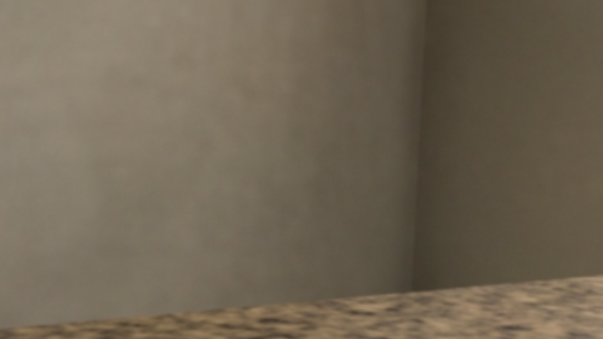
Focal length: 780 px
> Where along the depth axis is the spot at pixel (307, 311), counting from the camera? Round it.
roughly 116 cm
> Is it more than 80 cm from the camera to the spot at pixel (365, 311)? Return a boolean.
true
> How far is the spot at pixel (265, 315) from where the picture was taken? Round it.
roughly 112 cm
> What distance separates the spot at pixel (395, 302) from the camera? Round it.
roughly 124 cm
> please estimate depth for the spot at pixel (196, 335)
Round it.
roughly 99 cm
> How far is the spot at pixel (265, 315) to the spot at pixel (409, 331)? Round it.
roughly 21 cm
> what's the real distance the spot at pixel (307, 311) to the spot at pixel (395, 302)
Round it.
roughly 17 cm
